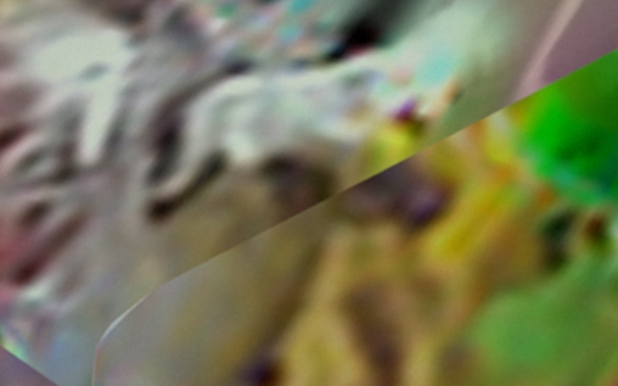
[request] Not the pixel distance, the real one: how far is the point at (359, 194) from the point at (195, 246)?
[reply] 24 millimetres
[request] Give an estimate of the distance between the point at (170, 51) and the point at (337, 93).
[reply] 28 millimetres
[request] how far apart the point at (190, 60) and the point at (403, 233)
[reply] 47 millimetres
[request] What's the range from the camera to the point at (337, 93)?
[reply] 520 millimetres
[request] How far away does the point at (195, 246) sit from the point where this was shot?
[reply] 517 millimetres
[request] I'd like the distance from the camera to the point at (385, 342).
[reply] 496 millimetres
[request] The point at (190, 60) closer than 260 millimetres to the lens?
[reply] nope
